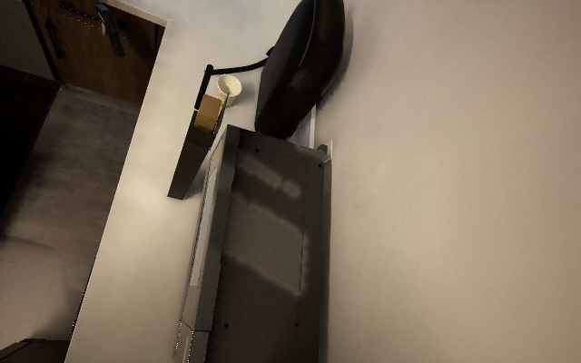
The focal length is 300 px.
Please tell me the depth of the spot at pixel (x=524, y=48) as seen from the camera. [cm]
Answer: 49.8
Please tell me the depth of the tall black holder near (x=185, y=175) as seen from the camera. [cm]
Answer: 76.4
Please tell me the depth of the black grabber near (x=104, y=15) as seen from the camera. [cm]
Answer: 100.2
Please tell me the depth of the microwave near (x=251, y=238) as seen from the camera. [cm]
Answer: 73.4
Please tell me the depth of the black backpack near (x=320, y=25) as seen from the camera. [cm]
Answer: 87.4
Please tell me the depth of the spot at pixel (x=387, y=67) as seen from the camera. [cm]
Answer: 83.5
